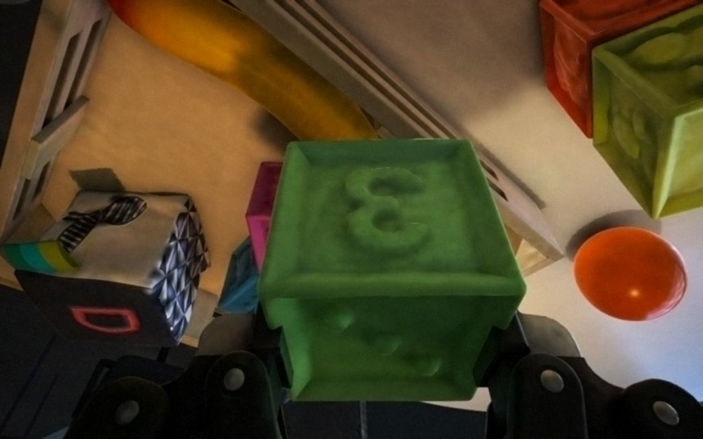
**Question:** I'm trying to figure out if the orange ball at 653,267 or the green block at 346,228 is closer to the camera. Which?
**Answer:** The green block

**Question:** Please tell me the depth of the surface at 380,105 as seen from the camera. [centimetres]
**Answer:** 17.3 cm

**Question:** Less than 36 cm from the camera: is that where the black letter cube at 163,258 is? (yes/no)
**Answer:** Yes

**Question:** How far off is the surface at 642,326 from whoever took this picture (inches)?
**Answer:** 16.5 in

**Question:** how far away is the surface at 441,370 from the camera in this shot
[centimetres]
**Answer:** 10.3 cm

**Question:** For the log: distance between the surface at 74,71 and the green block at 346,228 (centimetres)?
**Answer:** 18.8 cm

